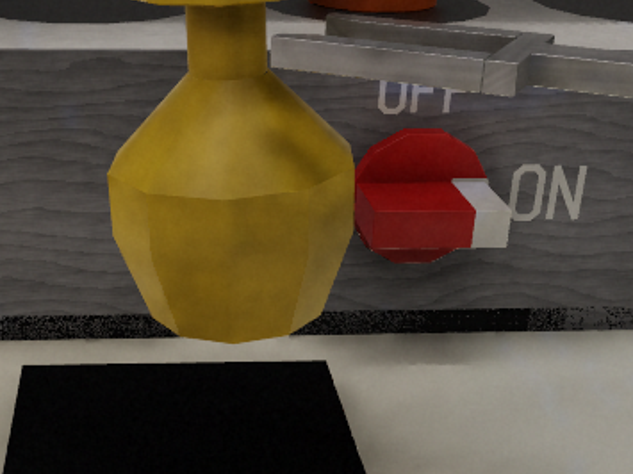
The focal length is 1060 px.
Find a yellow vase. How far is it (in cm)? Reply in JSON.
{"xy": [213, 207], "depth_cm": 17.6}
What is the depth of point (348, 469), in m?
0.224
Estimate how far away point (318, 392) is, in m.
0.253
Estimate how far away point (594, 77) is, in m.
0.156
